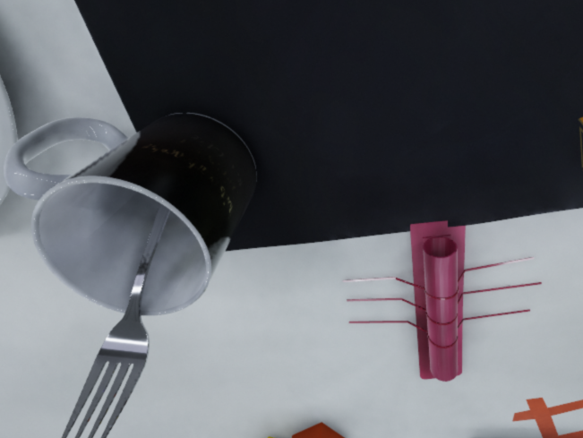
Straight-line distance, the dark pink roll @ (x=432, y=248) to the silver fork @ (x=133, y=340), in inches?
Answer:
roughly 8.5 in
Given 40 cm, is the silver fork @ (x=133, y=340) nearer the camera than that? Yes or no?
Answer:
yes
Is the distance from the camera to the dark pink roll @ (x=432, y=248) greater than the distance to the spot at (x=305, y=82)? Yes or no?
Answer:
yes
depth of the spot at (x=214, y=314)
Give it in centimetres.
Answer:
roughly 38.6 cm
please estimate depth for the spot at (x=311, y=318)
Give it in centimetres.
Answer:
roughly 37.0 cm
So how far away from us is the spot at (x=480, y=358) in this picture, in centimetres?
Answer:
roughly 37.0 cm
